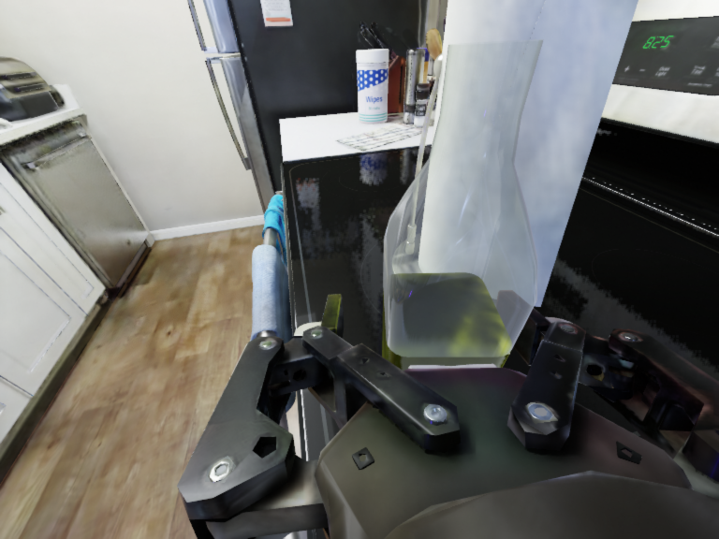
Prompt: At what distance from the camera does the paper towel holder at pixel (438, 65) appear in cm? Just the number.
Response: 22.4

Prompt: Estimate, in the real 3D scene, the distance from the tall silver pepper mill at pixel (413, 72) to the olive oil bottle at pixel (447, 239). Answer in cm. Just the number.
Response: 101.2

Prompt: How far would I have to move to get from the paper towel holder at pixel (438, 65) to the white patterned cloth at pixel (360, 138) in a straight line in cm? Just the number.
Response: 66.8

Prompt: depth from camera for the spot at (157, 447)
Answer in cm. Just the number.
Response: 104.0

Prompt: which of the olive oil bottle at pixel (447, 239) and the tall silver pepper mill at pixel (413, 72) does the camera see from farther away
Response: tall silver pepper mill

Prompt: How far back from the lens is the spot at (693, 346) in cm? Just the number.
Response: 26.2

Prompt: need distance the wooden spoon at pixel (432, 38) to the spot at (133, 333)
Answer in cm. Just the number.
Response: 184.5

Prompt: Between the spot at (712, 207) and the wooden spoon at pixel (432, 38), which is nearer the lens?
Response: spot at (712, 207)

